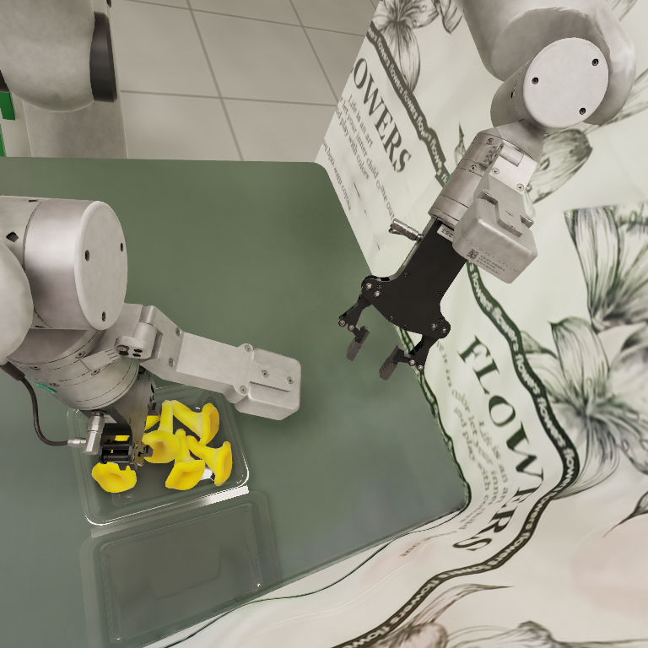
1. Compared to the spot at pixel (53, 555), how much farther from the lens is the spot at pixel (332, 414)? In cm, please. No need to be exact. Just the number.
16
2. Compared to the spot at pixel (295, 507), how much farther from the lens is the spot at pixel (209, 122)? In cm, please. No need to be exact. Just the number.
126
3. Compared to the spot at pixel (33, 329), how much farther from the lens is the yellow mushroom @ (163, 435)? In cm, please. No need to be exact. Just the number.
24
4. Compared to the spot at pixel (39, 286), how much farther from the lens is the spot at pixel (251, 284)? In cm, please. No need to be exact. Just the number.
44
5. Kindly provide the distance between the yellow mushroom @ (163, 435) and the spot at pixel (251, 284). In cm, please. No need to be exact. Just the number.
25
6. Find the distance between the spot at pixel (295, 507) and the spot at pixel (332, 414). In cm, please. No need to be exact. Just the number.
12
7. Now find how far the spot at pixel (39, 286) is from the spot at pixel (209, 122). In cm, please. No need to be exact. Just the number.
182
